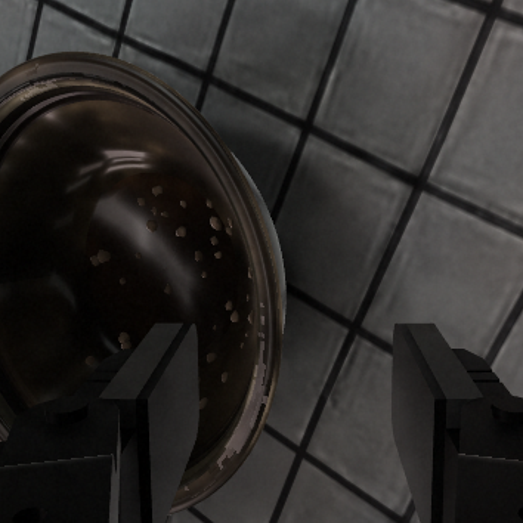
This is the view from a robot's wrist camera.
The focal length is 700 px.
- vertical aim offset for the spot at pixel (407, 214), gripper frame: 2.0cm up
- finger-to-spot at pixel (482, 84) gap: 9.7cm
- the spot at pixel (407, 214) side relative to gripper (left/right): right
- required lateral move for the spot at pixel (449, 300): right
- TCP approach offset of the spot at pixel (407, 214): 7.4cm
